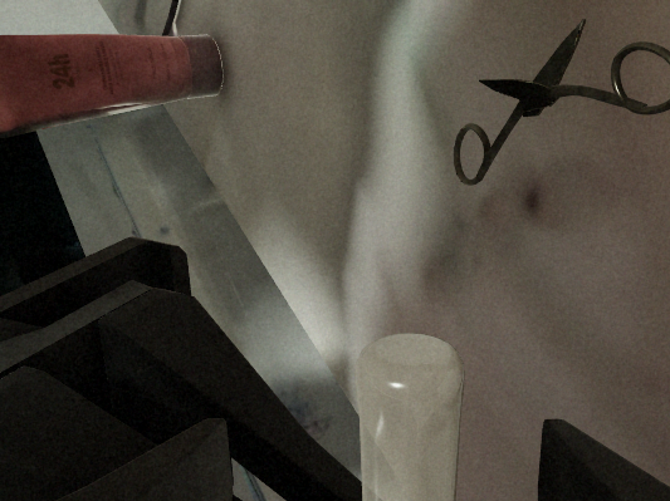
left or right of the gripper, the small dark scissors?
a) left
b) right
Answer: b) right
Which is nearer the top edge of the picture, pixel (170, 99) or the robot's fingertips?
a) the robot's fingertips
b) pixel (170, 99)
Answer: b) pixel (170, 99)
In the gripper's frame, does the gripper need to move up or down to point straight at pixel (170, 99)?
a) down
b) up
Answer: a) down
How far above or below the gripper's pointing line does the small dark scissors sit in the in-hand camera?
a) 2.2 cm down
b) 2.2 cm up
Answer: b) 2.2 cm up
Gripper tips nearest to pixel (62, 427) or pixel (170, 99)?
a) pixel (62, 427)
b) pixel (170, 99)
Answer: a) pixel (62, 427)
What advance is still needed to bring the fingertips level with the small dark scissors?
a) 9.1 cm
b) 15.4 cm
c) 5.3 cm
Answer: b) 15.4 cm
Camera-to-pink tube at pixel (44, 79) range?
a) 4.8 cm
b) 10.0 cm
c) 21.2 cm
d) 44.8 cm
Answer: d) 44.8 cm
